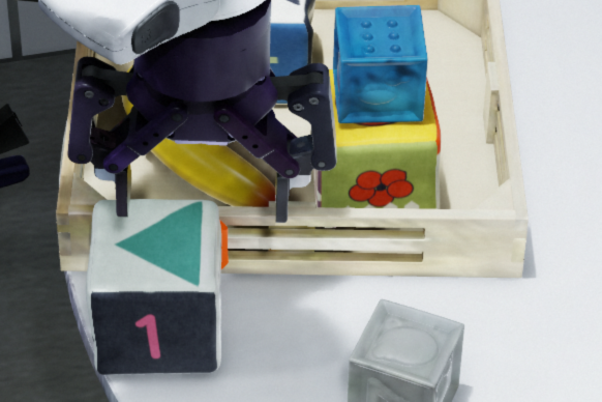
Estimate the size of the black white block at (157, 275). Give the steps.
True span ≈ 10.8 cm
Edges: (157, 198), (157, 374)
Span in the image = 374 - 198 = 176 px
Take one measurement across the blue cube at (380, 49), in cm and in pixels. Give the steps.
True span ≈ 7.5 cm
Edges: (380, 6), (380, 121)
Span in the image = 121 - 6 = 115 px
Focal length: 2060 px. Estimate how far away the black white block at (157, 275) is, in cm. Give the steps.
Distance from the camera = focal length * true span / span in the image = 2060 * 10.8 / 176 = 126.4 cm
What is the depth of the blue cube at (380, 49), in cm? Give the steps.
Distance from the camera = focal length * true span / span in the image = 2060 * 7.5 / 115 = 134.3 cm
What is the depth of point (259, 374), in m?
1.287
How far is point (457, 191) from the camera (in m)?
1.394
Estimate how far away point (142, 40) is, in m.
1.042
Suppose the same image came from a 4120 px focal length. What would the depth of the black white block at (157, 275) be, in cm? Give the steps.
Distance from the camera = focal length * true span / span in the image = 4120 * 10.8 / 176 = 252.8 cm
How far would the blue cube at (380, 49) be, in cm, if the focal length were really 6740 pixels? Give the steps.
Distance from the camera = focal length * true span / span in the image = 6740 * 7.5 / 115 = 439.6 cm
